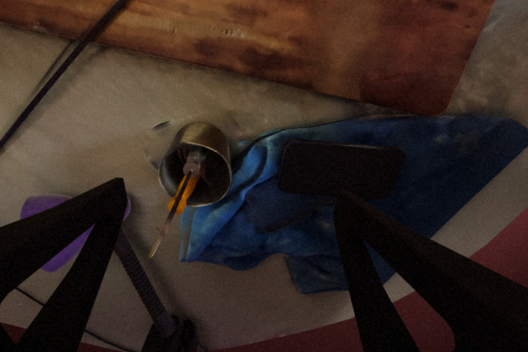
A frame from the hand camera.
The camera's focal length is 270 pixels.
The fingertips lie closer to one of the purple desk lamp located at (165, 340) and the black phone located at (340, 169): the black phone.
The fingertips lie closer to one of the spot at (312, 209) and the spot at (459, 168): the spot at (312, 209).
Relative to the camera, the spot at (288, 204) sits at a depth of 38 centimetres.
The spot at (288, 204) is positioned to the gripper's right.
